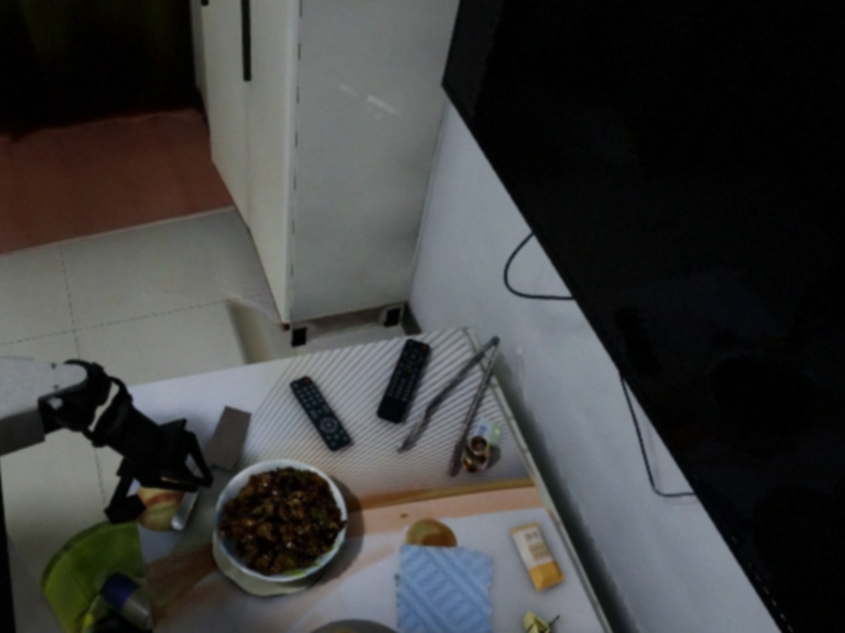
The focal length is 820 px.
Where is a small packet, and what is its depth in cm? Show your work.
Location: (539, 569)
Opposite edges: (524, 525), (551, 585)
Apparent size = √((551 - 524)² + (585 - 525)²) = 66 px
Physical size ≈ 9.1 cm
Distance from the camera = focal length × physical size / apparent size = 820 × 9.1 / 66 = 113.1 cm
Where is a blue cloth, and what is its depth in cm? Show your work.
Location: (445, 588)
Opposite edges: (396, 591), (488, 594)
Apparent size = √((488 - 396)² + (594 - 591)²) = 92 px
Physical size ≈ 12.8 cm
Distance from the camera = focal length × physical size / apparent size = 820 × 12.8 / 92 = 114.1 cm
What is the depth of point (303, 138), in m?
1.555
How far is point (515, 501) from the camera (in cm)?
123.6
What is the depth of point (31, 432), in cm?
95.7
